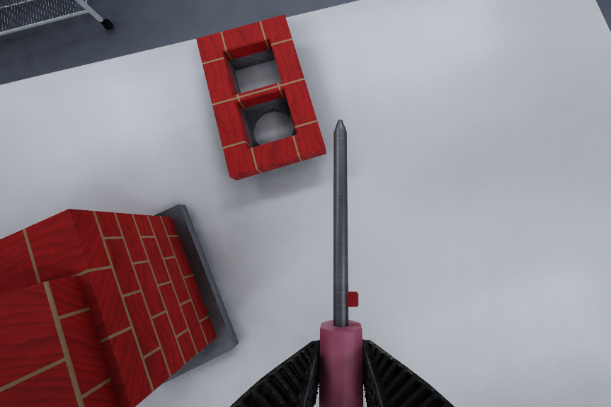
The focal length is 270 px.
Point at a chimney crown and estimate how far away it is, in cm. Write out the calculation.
Position in the image: (245, 44)
Edge pixels: (213, 110), (305, 83)
Apparent size = sqrt((305 - 213)^2 + (110 - 83)^2) = 96 px
Real size ≈ 8.1 cm
Depth = focal length * real size / apparent size = 270 * 8.1 / 96 = 22.8 cm
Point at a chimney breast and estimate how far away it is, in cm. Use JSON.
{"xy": [154, 313], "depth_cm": 16.9}
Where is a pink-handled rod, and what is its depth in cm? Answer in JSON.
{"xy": [350, 385], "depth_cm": 9.4}
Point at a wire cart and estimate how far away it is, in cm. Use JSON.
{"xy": [104, 23], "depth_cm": 112.9}
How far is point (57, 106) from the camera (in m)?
0.26
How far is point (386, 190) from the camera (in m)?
0.25
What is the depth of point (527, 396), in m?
0.22
